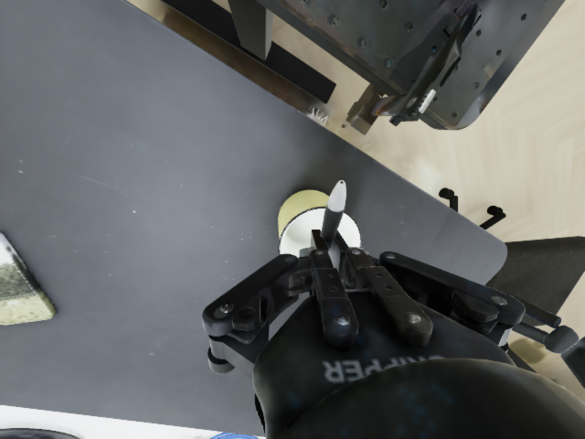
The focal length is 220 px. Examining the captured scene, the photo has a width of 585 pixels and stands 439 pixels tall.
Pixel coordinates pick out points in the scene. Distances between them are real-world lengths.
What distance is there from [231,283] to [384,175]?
11.23 inches

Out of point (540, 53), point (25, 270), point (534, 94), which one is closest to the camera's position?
point (25, 270)

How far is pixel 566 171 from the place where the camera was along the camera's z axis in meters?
1.205

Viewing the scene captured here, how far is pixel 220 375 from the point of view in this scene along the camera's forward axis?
1.444 feet

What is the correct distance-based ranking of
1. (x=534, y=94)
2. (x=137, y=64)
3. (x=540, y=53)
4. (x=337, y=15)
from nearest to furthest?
(x=337, y=15) < (x=137, y=64) < (x=540, y=53) < (x=534, y=94)

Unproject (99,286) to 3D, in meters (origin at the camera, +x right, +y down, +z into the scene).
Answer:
(-0.290, 0.101, 0.325)

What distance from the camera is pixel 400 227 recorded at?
0.345 meters

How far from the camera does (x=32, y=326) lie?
1.116 feet

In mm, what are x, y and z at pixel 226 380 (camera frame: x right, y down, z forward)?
(-137, 334, 449)

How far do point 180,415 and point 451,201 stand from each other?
1.332m

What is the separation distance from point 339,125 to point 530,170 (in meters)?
1.112

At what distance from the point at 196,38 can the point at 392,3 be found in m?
0.886

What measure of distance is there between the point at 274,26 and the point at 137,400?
1.164 metres

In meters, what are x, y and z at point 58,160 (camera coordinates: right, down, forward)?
(-0.271, -0.068, 0.252)

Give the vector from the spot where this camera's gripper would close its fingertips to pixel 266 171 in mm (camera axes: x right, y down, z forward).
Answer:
(-59, -80, 110)

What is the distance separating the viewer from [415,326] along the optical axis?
2.78 inches

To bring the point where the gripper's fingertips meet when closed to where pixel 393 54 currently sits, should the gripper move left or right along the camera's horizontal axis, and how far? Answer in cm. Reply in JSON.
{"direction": "right", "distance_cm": 6.6}

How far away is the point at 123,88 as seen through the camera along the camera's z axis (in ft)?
0.759

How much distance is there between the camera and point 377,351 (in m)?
0.070

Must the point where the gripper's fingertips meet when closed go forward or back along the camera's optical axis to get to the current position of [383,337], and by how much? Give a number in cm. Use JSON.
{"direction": "back", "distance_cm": 9.9}

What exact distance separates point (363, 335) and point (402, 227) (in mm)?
310

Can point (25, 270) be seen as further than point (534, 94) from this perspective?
No

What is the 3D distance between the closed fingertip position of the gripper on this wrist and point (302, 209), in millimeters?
66

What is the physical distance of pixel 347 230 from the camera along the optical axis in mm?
266

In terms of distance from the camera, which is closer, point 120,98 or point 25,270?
point 120,98

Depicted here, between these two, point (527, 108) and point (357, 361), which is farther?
point (527, 108)

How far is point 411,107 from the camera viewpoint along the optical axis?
7.51 inches
